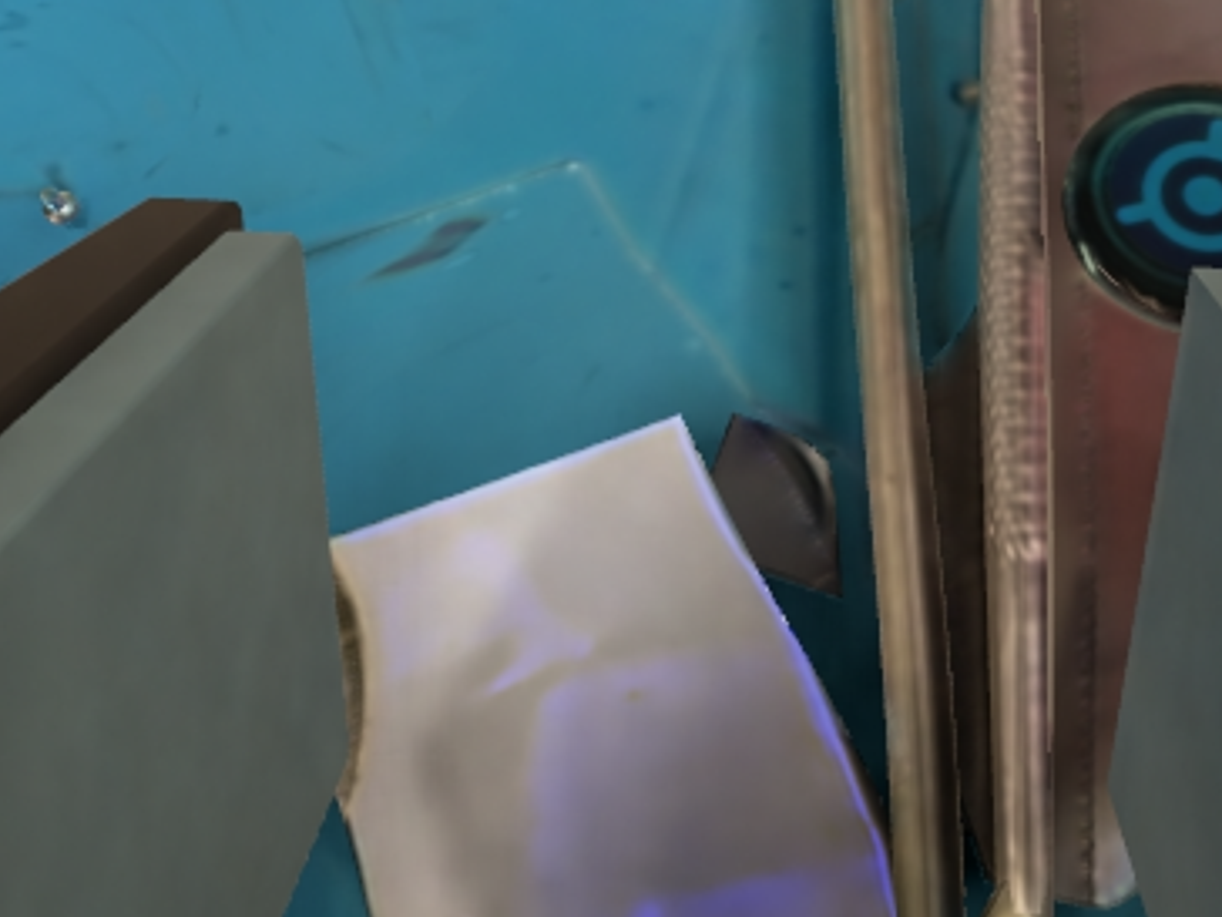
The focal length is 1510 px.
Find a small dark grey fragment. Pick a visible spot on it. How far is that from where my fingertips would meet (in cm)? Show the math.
Where the fingertips would meet: pixel (729, 529), depth ≈ 7.2 cm
Small dark grey fragment: pixel (800, 549), depth ≈ 9.7 cm
Ahead = object depth - fingertip depth = 9.7 - 7.2 = 2.5 cm
Right of the fingertips ≈ 0.4 cm
Down from the fingertips ≈ 0.3 cm
Distance = √(ahead² + right² + down²) = √(2.5² + 0.4² + 0.3²) = 2.5 cm
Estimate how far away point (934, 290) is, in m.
0.11
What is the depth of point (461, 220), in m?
0.11
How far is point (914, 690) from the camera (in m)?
0.09
